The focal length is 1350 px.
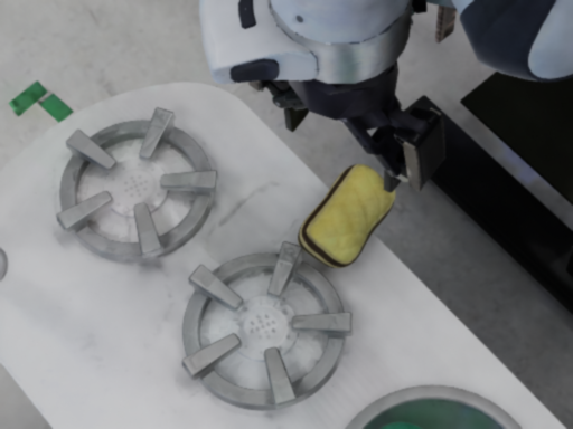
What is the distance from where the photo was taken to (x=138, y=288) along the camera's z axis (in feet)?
3.64

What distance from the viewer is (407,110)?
1.64m

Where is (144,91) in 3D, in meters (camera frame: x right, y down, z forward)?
(-0.126, -0.110, 1.195)

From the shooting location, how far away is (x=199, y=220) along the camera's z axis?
112.2cm

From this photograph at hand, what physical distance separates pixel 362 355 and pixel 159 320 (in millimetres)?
167

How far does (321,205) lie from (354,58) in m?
0.29

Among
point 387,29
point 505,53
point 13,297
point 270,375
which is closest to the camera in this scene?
point 505,53

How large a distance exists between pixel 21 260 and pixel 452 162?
64.5cm

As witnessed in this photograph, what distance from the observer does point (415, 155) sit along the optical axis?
89.6 centimetres

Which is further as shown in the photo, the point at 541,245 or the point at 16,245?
the point at 541,245

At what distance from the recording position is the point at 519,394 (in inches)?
41.33

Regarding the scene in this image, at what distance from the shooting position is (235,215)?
1135 millimetres

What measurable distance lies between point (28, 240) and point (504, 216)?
64.3 centimetres

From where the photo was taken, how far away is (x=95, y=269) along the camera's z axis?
112.0 centimetres

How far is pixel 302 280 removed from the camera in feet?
3.60

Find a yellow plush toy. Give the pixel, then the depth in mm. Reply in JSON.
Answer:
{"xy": [353, 215], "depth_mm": 1072}

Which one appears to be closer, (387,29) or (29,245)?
(387,29)

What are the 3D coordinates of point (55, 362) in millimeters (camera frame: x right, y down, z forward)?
(-186, 119, 1086)
